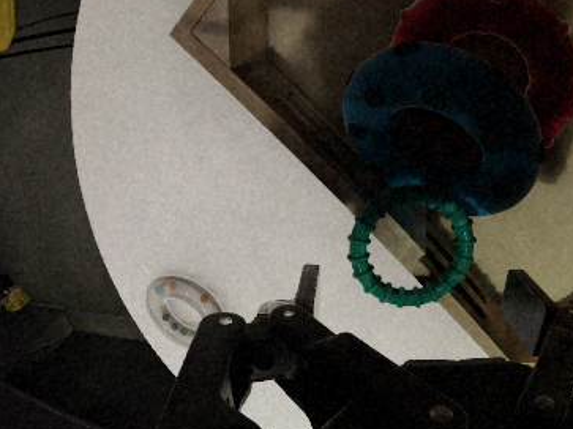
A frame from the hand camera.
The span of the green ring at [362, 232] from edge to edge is 2.3 inches.
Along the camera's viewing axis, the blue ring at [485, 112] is 4.9 inches out.
